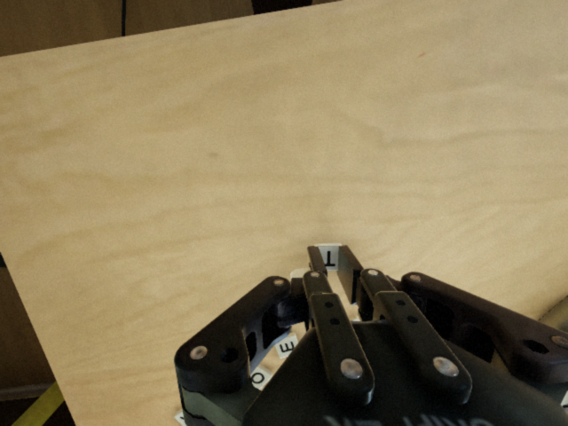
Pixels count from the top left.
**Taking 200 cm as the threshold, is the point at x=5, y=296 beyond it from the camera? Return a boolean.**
false

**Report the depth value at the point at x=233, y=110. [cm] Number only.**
16.6

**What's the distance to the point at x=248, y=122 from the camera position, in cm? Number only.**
16.8

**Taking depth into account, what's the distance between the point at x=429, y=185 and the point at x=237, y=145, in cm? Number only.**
14.0

